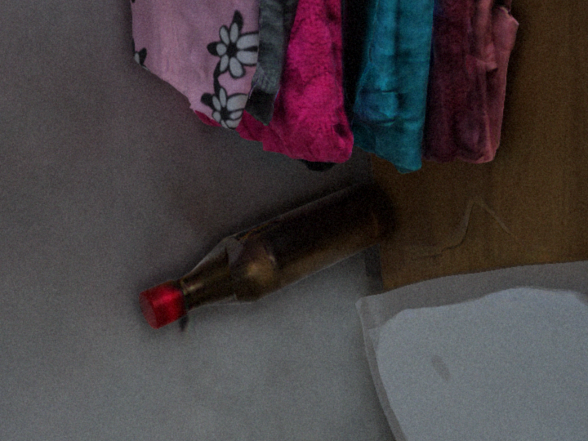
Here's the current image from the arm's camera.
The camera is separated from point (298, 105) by 18.0in.
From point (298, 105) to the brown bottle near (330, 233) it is 7.5in.
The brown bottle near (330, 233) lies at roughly 24.7in from the camera.
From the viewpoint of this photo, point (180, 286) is 22.8in away.
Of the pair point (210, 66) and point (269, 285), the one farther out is point (269, 285).
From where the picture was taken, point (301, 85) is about 17.8in away.
